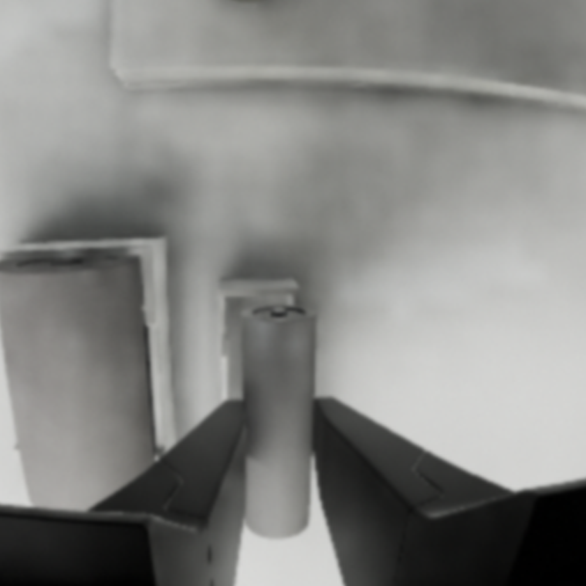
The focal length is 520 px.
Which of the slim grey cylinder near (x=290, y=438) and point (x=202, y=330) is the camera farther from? point (x=202, y=330)
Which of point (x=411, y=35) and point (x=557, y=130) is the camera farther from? point (x=557, y=130)
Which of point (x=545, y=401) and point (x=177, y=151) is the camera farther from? point (x=545, y=401)
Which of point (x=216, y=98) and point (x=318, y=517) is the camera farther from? point (x=318, y=517)
